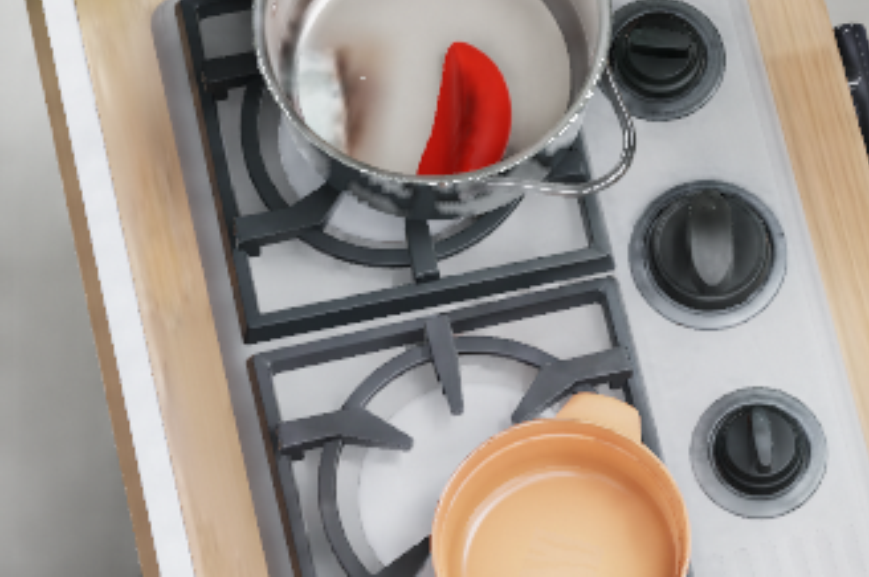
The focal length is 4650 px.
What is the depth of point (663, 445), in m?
1.690
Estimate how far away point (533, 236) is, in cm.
171.8
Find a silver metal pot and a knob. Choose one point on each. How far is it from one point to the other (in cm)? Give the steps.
Silver metal pot: pixel (340, 1), depth: about 172.6 cm
Knob: pixel (708, 273), depth: about 169.2 cm
Gap in the image plane: about 16.9 cm
Depth gap = 172.6 - 169.2 = 3.4 cm
Total distance = sqrt(gap in the image plane^2 + depth gap^2) = sqrt(16.9^2 + 3.4^2) = 17.2 cm
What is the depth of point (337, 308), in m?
1.694
